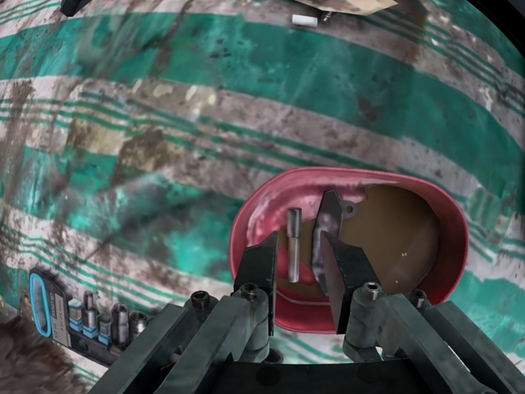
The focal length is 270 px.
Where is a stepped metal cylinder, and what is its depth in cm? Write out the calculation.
Pixel: (293, 273)
Endpoints: (294, 207), (294, 282)
Apparent size = 282 - 207 = 75 px
True size ≈ 6.3 cm
Depth = focal length · true size / apparent size = 270 · 6.3 / 75 = 22.7 cm
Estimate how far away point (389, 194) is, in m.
0.21
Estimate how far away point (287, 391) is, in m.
0.04
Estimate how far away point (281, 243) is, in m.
0.23
